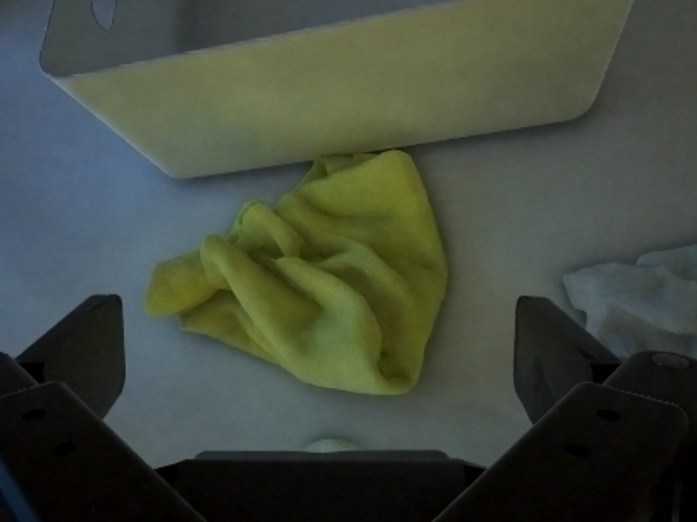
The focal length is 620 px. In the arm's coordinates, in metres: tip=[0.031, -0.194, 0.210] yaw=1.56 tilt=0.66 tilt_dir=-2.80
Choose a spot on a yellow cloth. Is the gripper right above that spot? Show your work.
Yellow cloth: at (279, 288)
Where the gripper would land: (432, 442)
Gap right in the image ≈ -0.088 m
Gap up in the image ≈ 0.094 m
Image right, in the arm's axes = (cos(yaw), sin(yaw)) = (cos(1.56), sin(1.56)) = (0.011, 1.000)
Image up, in the arm's axes = (-sin(yaw), cos(yaw)) = (-1.000, 0.011)
Move = gap right × image right + gap up × image up = -0.088 × (0.011, 1.000) + 0.094 × (-1.000, 0.011) = (-0.095, -0.087) m
Target = tip + move = (0.031, -0.194) + (-0.095, -0.087) = (-0.064, -0.281) m
Distance to move = √((-0.095)² + (-0.087)²) = 0.129 m
Lined up (within 0.02 m)? 0.129 ≥ 0.02, so no
